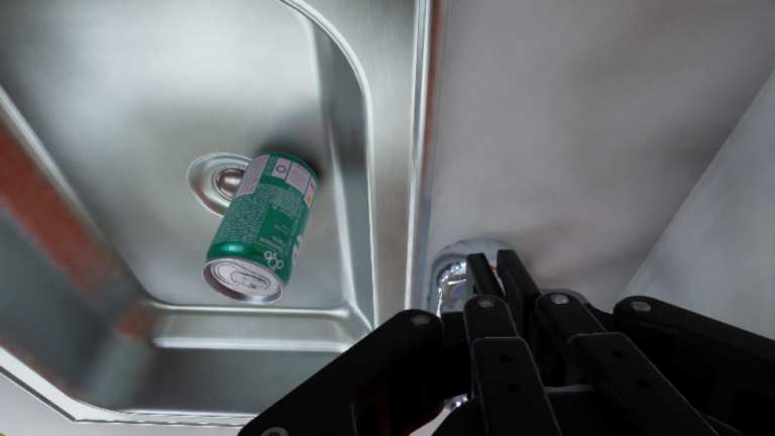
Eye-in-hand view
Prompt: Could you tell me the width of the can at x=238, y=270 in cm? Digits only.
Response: 5.6

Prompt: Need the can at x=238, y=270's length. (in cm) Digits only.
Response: 11.2

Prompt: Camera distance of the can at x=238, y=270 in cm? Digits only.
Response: 29.5

